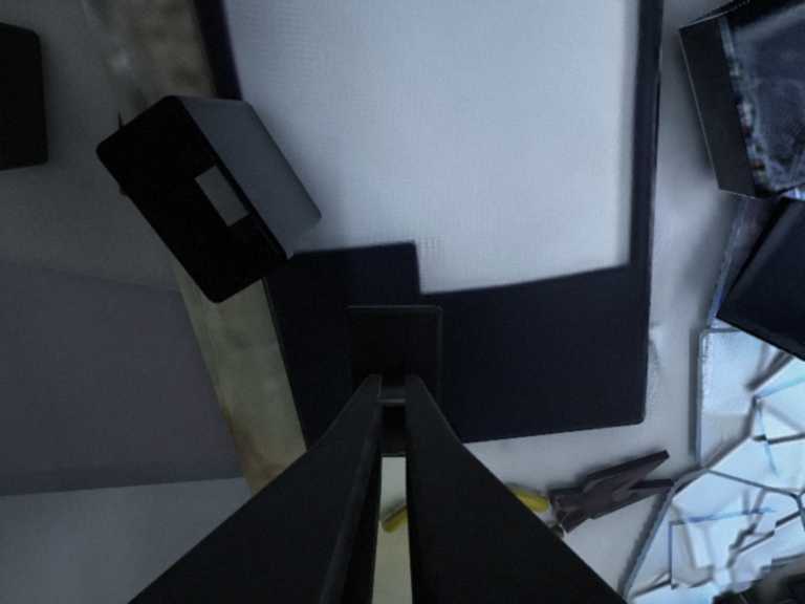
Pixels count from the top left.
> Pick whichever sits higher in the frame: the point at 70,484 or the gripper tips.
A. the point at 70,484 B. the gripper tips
B
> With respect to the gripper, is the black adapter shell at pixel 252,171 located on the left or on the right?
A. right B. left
B
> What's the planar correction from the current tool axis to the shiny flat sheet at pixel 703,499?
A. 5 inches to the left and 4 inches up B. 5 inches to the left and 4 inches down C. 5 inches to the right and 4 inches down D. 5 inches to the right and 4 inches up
C
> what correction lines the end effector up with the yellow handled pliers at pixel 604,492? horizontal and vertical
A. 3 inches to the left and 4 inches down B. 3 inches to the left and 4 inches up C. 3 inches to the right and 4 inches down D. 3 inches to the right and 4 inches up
C
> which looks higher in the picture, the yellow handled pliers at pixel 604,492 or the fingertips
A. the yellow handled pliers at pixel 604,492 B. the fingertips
B
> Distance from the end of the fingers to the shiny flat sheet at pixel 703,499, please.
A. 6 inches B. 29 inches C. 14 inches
A
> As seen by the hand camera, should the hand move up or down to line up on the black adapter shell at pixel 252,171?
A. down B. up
B
